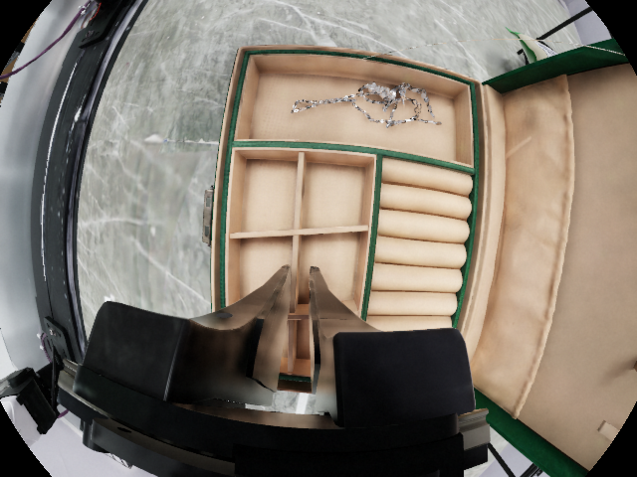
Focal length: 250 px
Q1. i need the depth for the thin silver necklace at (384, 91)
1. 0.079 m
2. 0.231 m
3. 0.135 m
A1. 3

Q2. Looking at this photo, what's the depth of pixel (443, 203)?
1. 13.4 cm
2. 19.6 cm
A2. 1

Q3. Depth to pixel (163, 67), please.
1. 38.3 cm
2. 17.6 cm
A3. 2

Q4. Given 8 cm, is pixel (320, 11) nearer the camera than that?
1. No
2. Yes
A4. 1

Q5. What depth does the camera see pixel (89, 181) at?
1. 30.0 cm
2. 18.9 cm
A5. 2

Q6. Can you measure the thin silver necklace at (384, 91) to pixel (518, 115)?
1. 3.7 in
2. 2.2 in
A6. 1

